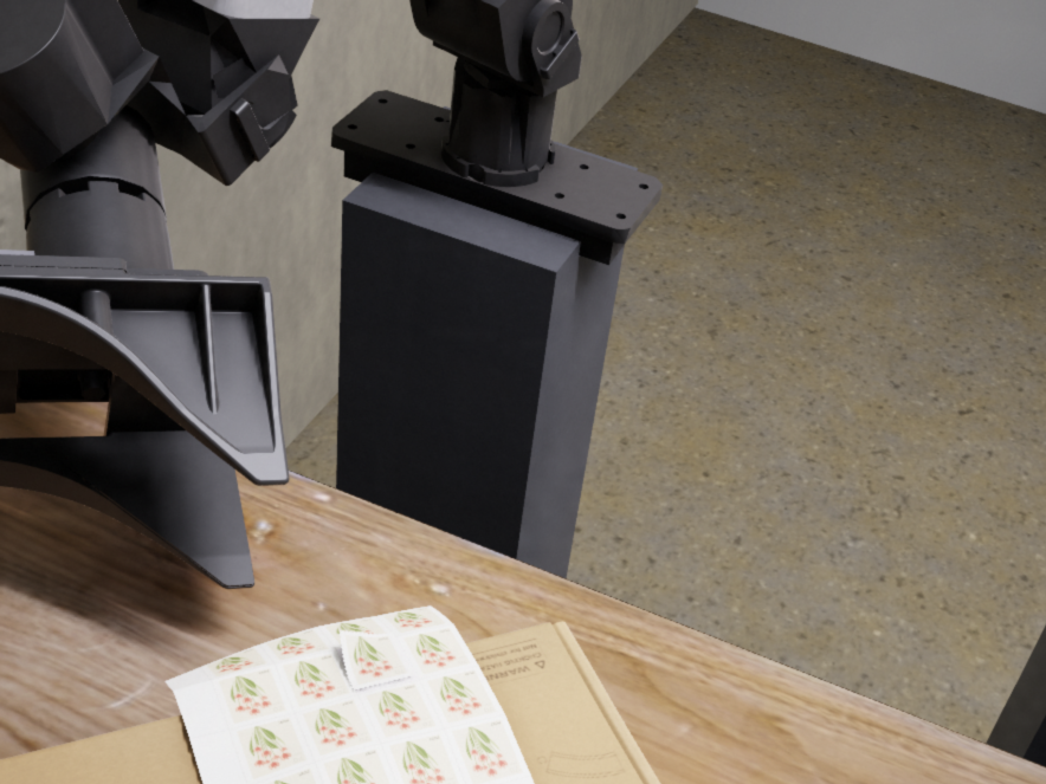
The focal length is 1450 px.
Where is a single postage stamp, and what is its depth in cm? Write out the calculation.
Position in the image: (365, 660)
Edge pixels: (344, 661), (399, 647)
Apparent span = sqrt((399 - 344)^2 + (661 - 647)^2) = 57 px
Physical span: about 2.1 cm
Depth = focal length * physical span / apparent span = 1450 * 2.1 / 57 = 53.4 cm
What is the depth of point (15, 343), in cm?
54.3
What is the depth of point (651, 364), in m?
2.228
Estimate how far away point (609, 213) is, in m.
0.863
